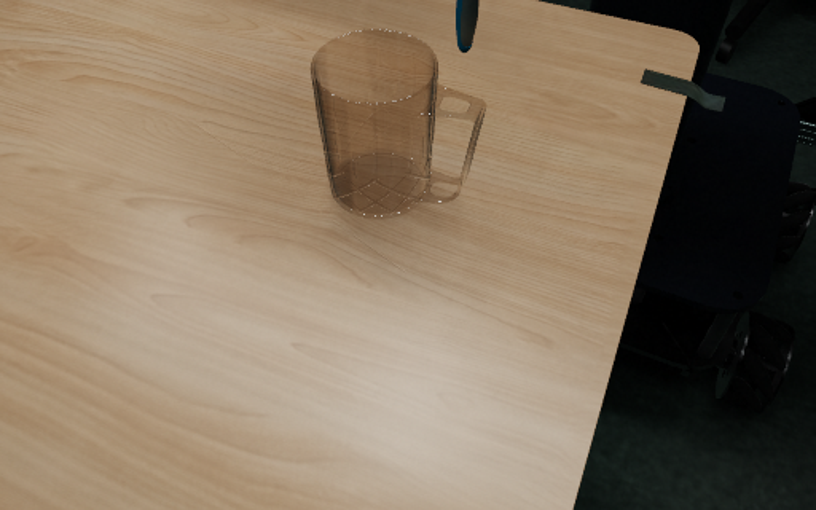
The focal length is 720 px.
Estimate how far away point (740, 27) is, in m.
1.601
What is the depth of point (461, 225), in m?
0.486
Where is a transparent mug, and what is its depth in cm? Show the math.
Pixel: (391, 172)
Edges: (387, 30), (418, 205)
Size in pixels = √((418 − 387)² + (205 − 30)²) = 178 px
Physical size ≈ 11.4 cm
Depth = focal length × physical size / size in pixels = 720 × 11.4 / 178 = 46.1 cm
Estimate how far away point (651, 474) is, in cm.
103.1
